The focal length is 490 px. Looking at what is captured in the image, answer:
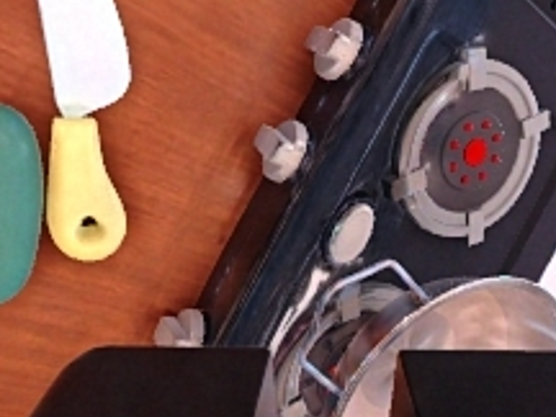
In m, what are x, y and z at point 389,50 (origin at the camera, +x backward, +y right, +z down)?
(-0.186, 0.046, -0.064)

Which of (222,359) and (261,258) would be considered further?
(261,258)

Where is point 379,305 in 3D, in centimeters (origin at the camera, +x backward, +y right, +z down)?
(-22.4, 4.8, 4.1)

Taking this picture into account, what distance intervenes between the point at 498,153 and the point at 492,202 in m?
0.025

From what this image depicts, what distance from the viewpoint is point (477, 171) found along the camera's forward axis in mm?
216

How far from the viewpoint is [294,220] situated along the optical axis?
0.200 meters

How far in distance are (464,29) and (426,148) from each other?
5.2 cm

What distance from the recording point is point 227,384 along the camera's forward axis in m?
0.047

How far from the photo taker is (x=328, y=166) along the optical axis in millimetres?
194

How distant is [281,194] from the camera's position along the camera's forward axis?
205 mm

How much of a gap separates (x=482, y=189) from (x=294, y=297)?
0.101 m

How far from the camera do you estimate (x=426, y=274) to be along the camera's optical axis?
23.4 centimetres

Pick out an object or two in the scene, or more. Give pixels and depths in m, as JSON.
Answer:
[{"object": "toy knife", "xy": [73, 3], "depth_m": 0.175}]

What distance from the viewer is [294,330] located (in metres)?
0.211

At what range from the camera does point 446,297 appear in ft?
0.450

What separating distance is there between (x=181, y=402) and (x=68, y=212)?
0.164 m
